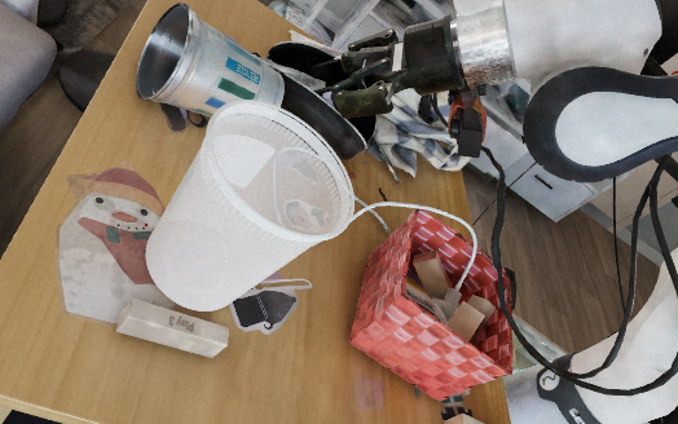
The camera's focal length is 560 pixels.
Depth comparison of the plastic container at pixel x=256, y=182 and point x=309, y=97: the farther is point x=309, y=97.
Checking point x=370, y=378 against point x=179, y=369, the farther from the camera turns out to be point x=370, y=378.
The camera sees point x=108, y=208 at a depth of 0.435 meters.
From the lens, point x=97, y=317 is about 0.383 meters away.
